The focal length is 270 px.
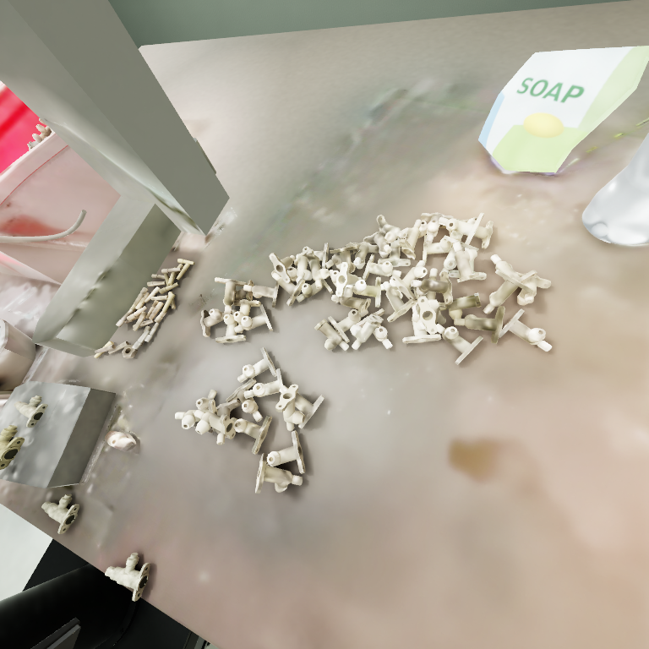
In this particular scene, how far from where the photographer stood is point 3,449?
347mm

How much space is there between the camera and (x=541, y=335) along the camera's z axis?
0.308 meters

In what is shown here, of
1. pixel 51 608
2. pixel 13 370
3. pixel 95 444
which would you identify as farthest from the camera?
pixel 51 608

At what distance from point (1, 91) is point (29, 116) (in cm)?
5.6

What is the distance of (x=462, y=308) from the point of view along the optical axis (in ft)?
1.145

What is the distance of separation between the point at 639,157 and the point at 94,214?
2.844 ft

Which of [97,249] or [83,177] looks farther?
[83,177]

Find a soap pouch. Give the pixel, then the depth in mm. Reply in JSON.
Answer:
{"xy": [526, 135], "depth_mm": 396}

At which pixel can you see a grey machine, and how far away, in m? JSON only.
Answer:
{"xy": [119, 97], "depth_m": 0.338}

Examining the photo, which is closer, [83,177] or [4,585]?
[83,177]

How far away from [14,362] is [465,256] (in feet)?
2.339

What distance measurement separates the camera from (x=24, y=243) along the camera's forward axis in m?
0.466

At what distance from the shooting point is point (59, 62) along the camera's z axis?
11.11 inches

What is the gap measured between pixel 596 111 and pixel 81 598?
3.961 ft

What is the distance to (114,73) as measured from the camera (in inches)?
12.87

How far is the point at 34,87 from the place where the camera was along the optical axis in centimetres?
32.7

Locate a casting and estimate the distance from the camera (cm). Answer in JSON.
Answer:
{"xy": [295, 416], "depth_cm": 32.4}

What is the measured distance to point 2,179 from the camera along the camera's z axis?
432 millimetres

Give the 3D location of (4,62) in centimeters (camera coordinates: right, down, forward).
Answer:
(-36.6, -29.9, 30.9)

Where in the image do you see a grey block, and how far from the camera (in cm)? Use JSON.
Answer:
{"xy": [55, 442], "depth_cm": 35.5}

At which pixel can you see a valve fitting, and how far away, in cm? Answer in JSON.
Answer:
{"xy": [71, 515], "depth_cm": 34.7}

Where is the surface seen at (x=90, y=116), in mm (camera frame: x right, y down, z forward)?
(-292, -260, 337)

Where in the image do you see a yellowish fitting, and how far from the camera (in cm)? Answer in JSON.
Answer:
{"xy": [14, 447], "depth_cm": 35.4}
